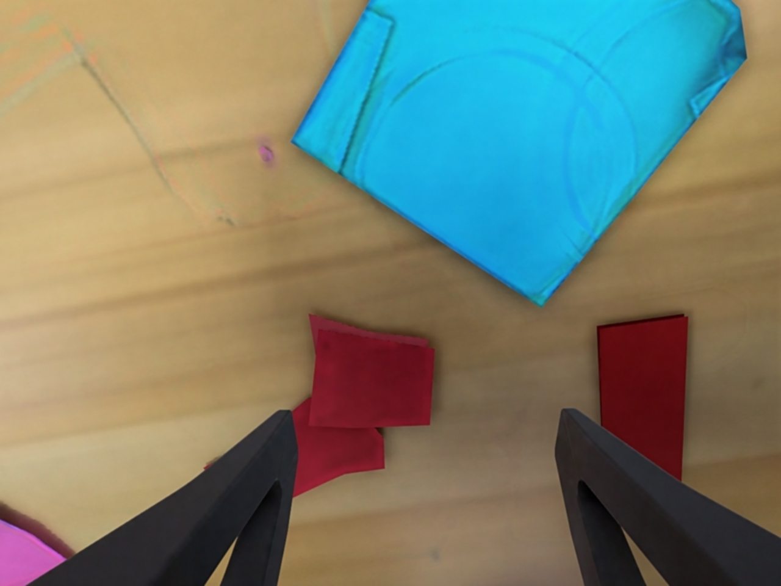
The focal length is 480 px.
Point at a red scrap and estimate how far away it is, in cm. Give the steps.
Location: (345, 392)
Opposite edges: (313, 377), (431, 389)
Apparent size = sqrt((431 - 313)**2 + (389 - 377)**2) = 119 px
True size ~ 4.0 cm
Distance = focal length * true size / apparent size = 480 * 4.0 / 119 = 16.1 cm
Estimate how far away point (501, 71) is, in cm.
13.1
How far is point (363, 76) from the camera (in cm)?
13.2
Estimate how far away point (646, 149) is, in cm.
13.6
